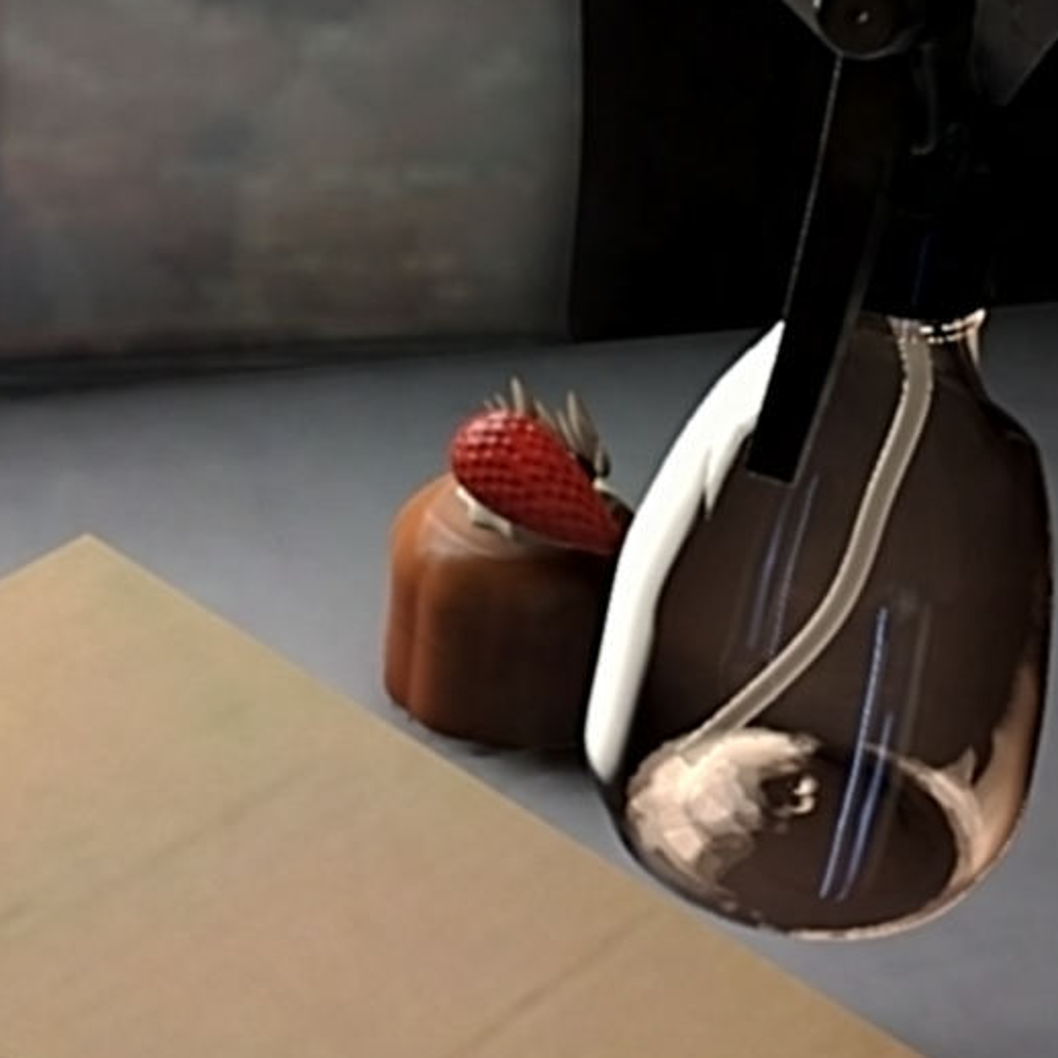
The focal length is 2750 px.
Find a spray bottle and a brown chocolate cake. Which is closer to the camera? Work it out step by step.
Spray bottle: pixel (871, 738), depth ≈ 43.7 cm
Brown chocolate cake: pixel (521, 668), depth ≈ 57.0 cm
Compare the depths: 43.7 < 57.0
Answer: spray bottle
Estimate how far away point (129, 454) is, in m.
0.67
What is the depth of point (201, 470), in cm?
67.0
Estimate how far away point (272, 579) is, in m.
0.63
